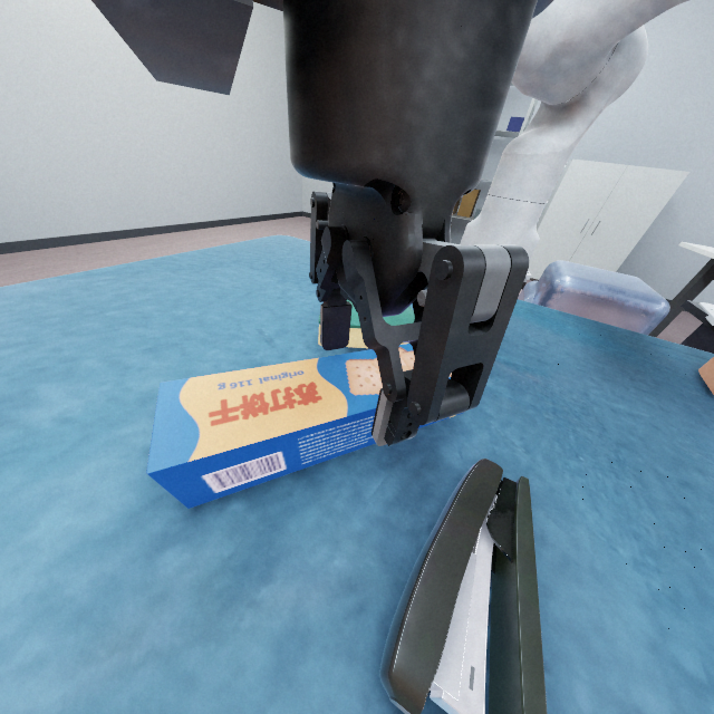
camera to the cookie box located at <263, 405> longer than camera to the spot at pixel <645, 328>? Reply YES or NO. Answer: NO
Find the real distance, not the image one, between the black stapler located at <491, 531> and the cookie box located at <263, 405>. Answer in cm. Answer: 14.0 centimeters
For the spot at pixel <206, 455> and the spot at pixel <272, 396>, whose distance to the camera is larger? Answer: the spot at pixel <272, 396>
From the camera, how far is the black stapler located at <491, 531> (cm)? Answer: 13.2 centimeters
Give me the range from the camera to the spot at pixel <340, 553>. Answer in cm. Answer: 13.7 centimeters
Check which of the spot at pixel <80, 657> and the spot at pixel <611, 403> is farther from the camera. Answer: the spot at pixel <611, 403>
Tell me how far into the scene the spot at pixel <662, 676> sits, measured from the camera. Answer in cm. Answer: 11.5 centimeters
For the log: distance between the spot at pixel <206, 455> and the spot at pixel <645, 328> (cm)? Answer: 76.9 centimeters
